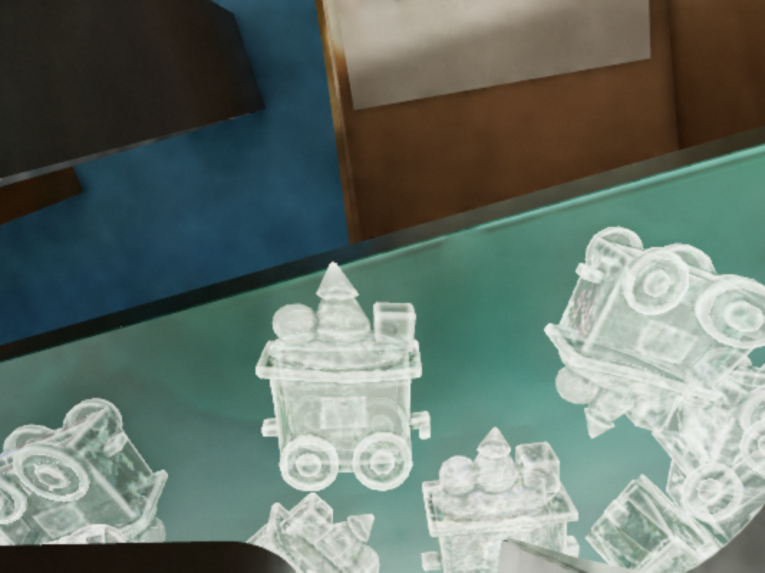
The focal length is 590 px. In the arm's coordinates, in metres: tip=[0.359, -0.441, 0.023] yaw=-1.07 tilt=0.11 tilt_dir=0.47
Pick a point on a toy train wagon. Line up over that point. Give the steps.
Toy train wagon: pixel (368, 418)
Going straight down, the gripper lands at: (355, 427)
Error right in the image ≈ 0.004 m
Error up in the image ≈ 0.003 m
Image right, in the arm's axes = (cos(yaw), sin(yaw)) = (cos(-1.07), sin(-1.07)) = (0.480, -0.877)
Image up, in the arm's axes = (-sin(yaw), cos(yaw)) = (0.877, 0.480)
Move = error right · image right + error up · image up = 0.004 · (0.480, -0.877) + 0.003 · (0.877, 0.480) = (0.005, -0.002) m
Goal = tip + move = (0.359, -0.441) + (0.005, -0.002) = (0.364, -0.443) m
Length of the move = √(0.005² + (-0.002)²) = 0.005 m
Lined up before the move (within 0.02 m)? 0.005 < 0.02, so yes
